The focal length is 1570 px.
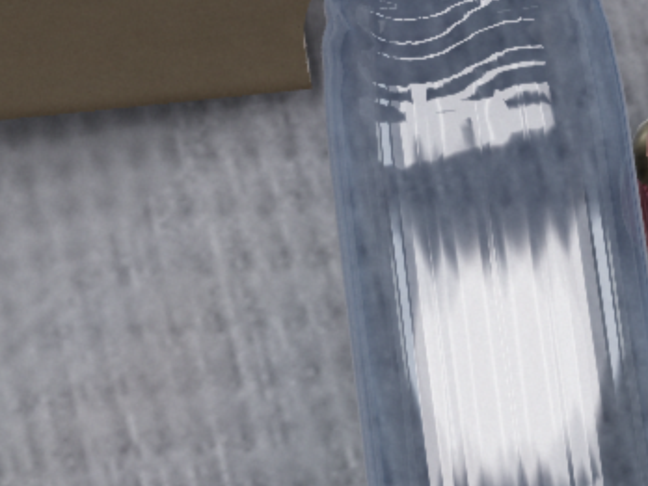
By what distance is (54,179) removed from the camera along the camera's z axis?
32.0 cm

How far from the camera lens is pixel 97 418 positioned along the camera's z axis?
31.4 centimetres

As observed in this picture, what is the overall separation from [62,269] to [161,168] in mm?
28

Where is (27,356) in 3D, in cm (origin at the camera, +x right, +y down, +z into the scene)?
(-5.8, 2.2, 31.5)

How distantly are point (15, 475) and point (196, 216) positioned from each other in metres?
0.06

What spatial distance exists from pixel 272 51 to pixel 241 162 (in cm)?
3.6

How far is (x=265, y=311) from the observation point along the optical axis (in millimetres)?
317

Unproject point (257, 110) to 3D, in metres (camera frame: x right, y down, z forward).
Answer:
(-0.013, -0.027, 0.322)

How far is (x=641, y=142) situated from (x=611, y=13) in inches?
1.42

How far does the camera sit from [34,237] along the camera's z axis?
31.8 cm

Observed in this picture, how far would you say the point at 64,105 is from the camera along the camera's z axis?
0.31 metres

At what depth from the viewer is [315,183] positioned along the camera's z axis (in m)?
0.32

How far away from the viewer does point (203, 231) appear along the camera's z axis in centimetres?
31.9

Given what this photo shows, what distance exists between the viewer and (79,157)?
0.32 m

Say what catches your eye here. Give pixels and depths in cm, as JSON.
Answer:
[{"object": "clear plastic bottle", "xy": [457, 302], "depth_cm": 26.0}]
